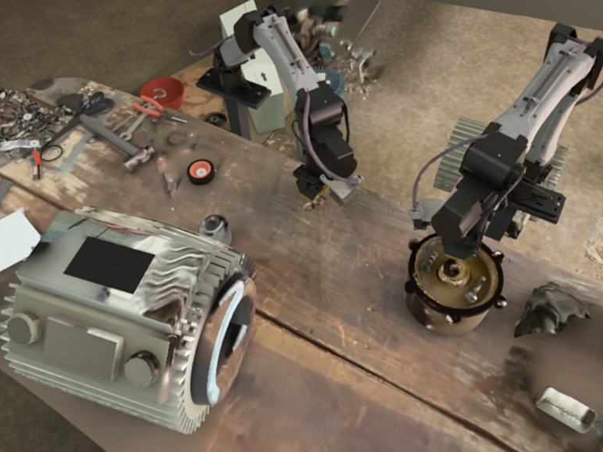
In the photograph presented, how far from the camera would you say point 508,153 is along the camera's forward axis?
729mm

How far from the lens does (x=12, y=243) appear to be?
110.4 cm

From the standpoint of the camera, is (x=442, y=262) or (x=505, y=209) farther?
(x=505, y=209)

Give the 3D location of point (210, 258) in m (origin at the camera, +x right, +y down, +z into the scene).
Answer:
(-0.140, 0.050, 0.748)

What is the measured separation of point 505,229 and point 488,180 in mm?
528

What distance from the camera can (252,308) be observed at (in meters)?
0.87

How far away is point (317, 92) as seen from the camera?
931 millimetres

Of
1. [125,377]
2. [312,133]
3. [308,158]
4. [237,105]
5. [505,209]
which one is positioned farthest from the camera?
[237,105]

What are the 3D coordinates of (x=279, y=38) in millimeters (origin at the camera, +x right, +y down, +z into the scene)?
(-43, -365, 952)

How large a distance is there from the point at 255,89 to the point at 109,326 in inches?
35.11

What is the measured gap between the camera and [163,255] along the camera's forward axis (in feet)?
2.30

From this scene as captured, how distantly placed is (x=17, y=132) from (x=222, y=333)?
0.97m

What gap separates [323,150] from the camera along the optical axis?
96.6cm

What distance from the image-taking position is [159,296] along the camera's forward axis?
664 millimetres

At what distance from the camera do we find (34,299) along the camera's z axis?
68.5cm

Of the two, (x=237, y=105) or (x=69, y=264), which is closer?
(x=69, y=264)

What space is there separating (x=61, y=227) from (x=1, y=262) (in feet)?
1.51
